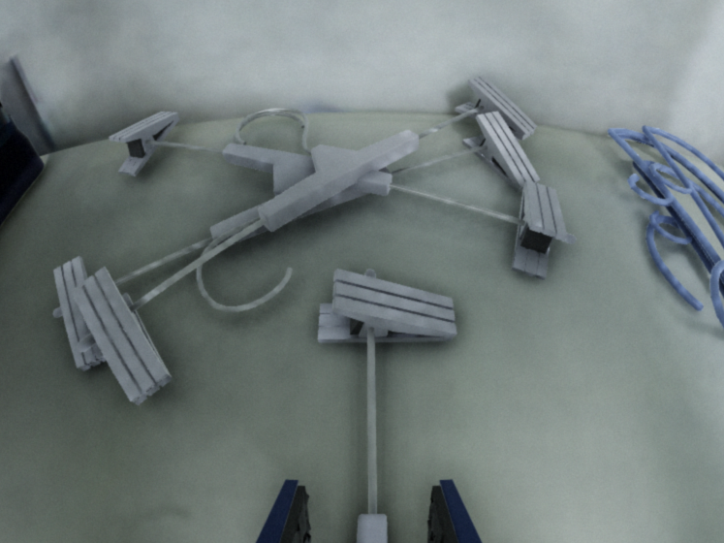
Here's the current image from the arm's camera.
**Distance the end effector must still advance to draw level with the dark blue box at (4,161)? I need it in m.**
Around 0.120 metres

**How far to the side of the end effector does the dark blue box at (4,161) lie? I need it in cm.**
Left: 29.9 centimetres

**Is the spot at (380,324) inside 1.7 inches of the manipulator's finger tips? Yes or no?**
No

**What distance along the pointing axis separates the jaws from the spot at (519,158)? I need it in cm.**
Around 12.9 centimetres

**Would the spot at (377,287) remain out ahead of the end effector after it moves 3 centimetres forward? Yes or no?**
Yes

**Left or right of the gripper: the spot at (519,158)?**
Right

